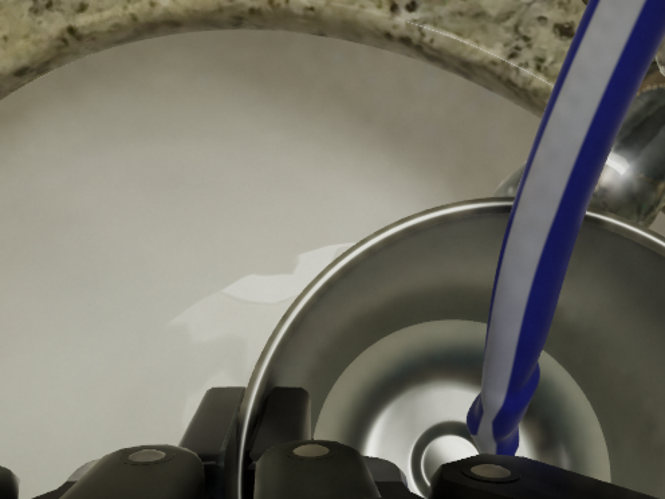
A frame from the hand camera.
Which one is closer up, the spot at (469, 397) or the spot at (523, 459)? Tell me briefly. The spot at (523, 459).
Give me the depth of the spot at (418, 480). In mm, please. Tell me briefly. The spot at (418, 480) sits about 194mm away.
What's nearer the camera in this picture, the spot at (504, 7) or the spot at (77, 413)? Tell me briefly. the spot at (504, 7)
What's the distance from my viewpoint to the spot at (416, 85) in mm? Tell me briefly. 360mm from the camera.
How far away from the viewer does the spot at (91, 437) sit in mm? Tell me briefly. I'd estimate 384mm.
